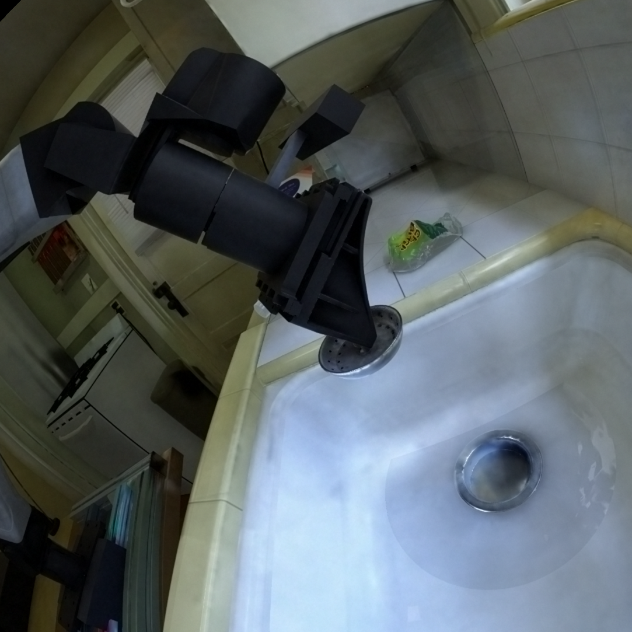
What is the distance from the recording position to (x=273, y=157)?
1.219m

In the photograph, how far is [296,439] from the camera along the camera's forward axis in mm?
360

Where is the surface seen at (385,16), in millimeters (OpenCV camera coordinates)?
(89, -437, 295)

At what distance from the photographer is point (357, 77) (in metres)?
0.763

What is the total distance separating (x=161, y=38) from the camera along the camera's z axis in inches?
29.64

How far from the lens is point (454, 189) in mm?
551

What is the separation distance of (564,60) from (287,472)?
55.3 centimetres

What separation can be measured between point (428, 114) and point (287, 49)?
512mm

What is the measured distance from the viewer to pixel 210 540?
8.60 inches

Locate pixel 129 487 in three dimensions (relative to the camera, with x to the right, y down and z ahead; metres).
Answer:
(-0.348, 0.308, 0.440)

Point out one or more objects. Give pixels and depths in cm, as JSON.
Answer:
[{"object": "dark rounded container", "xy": [176, 401], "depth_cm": 151.3}, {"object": "green snack packet", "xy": [408, 251], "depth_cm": 39.5}]

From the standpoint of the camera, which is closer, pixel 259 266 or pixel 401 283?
pixel 259 266

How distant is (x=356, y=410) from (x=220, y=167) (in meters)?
0.345

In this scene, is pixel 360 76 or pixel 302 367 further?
pixel 360 76

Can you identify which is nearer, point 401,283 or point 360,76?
point 401,283

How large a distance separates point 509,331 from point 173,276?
175.0cm

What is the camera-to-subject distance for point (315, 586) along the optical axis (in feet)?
0.729

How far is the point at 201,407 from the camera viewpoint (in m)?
1.651
